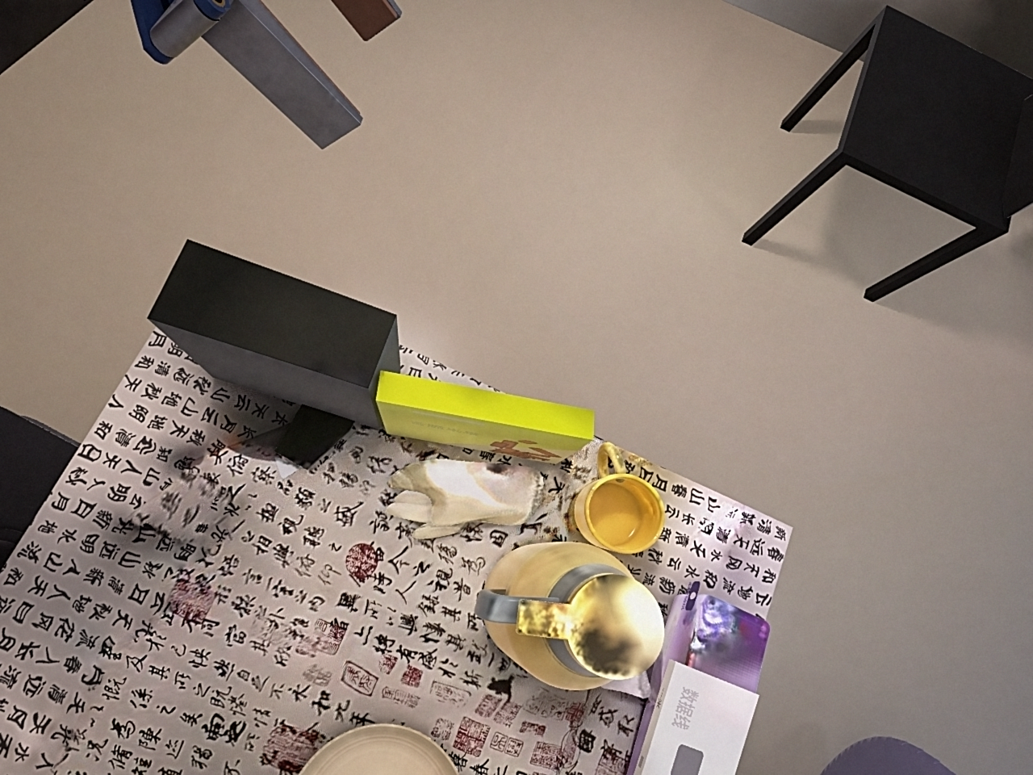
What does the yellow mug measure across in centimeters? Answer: 9.9 cm
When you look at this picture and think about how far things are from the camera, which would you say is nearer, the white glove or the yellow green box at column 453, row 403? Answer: The yellow green box
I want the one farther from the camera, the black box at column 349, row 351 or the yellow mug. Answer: The yellow mug
